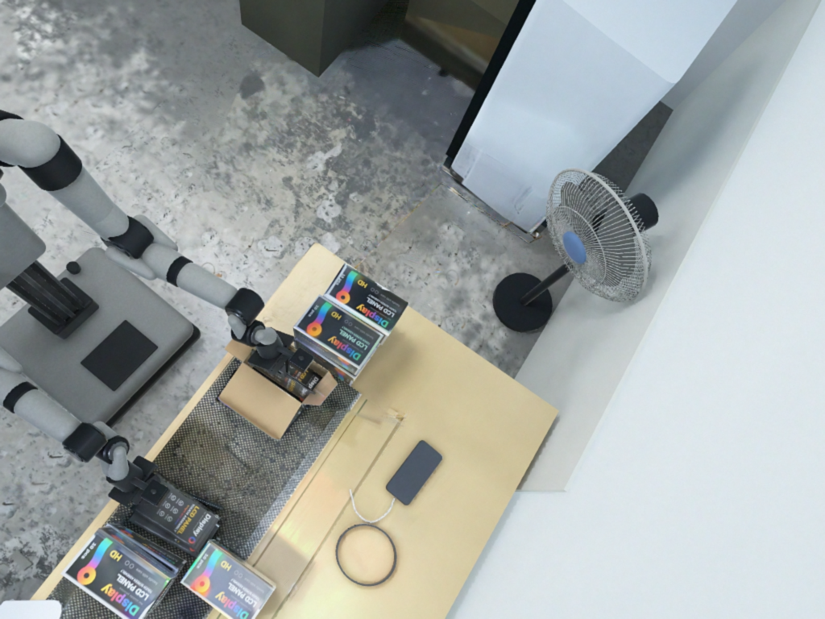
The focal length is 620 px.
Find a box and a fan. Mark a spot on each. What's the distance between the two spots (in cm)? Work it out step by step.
Box: at (112, 585), depth ≈ 120.5 cm
Fan: at (528, 299), depth ≈ 253.8 cm
Difference across the image ≈ 121.7 cm
Depth difference = 253.8 - 120.5 = 133.3 cm
Straight-line distance = sqrt(difference across the image^2 + depth difference^2) = sqrt(121.7^2 + 133.3^2) = 180.5 cm
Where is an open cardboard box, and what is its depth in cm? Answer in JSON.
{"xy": [263, 411], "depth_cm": 147.2}
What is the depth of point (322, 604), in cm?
145.6
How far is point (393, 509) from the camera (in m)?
1.547
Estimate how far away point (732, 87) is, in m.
2.308
